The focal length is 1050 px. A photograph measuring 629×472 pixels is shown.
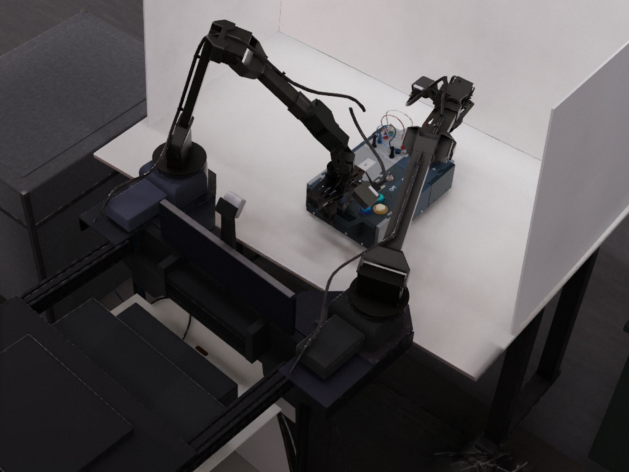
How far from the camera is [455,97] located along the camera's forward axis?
2.346 meters

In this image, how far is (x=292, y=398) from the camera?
7.202 ft

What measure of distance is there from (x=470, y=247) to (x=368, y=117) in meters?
0.528

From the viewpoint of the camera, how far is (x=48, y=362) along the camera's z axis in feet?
6.666

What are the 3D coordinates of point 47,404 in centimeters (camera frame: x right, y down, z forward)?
(-49.9, 31.4, 196.3)

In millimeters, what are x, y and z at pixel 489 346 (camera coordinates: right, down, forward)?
(379, 239, 2278)

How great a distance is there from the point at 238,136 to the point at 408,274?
84.0cm

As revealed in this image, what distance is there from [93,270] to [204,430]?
0.490m

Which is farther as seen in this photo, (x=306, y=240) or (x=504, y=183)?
(x=504, y=183)

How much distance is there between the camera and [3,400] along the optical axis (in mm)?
1964

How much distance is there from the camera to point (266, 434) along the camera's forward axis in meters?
2.460

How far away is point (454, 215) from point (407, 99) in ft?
1.507

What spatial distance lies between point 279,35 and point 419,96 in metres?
0.792

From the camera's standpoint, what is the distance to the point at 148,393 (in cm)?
209.1

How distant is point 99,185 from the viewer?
2998 millimetres

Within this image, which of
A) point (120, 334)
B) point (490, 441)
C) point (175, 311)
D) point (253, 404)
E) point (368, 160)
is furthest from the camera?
point (490, 441)

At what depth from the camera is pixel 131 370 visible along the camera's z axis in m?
2.128

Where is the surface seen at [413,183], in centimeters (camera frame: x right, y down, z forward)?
(19.9, -10.6, 211.2)

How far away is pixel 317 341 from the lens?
2074mm

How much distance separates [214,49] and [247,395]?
2.257 feet

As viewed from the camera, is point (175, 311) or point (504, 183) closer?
point (175, 311)

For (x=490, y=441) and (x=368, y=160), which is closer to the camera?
(x=368, y=160)

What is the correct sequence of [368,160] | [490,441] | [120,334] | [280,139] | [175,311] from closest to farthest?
[120,334] → [175,311] → [368,160] → [280,139] → [490,441]
